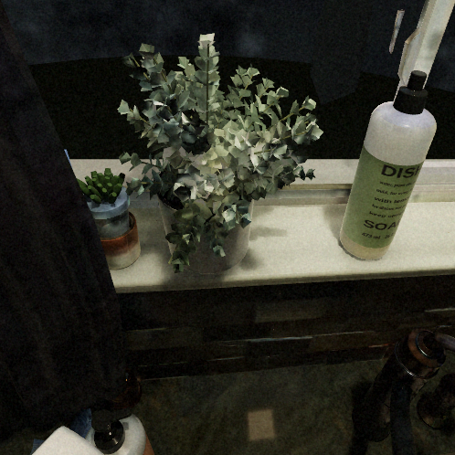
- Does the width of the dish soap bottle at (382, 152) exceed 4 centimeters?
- Yep.
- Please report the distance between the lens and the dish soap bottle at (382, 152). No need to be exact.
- ~35 centimeters.
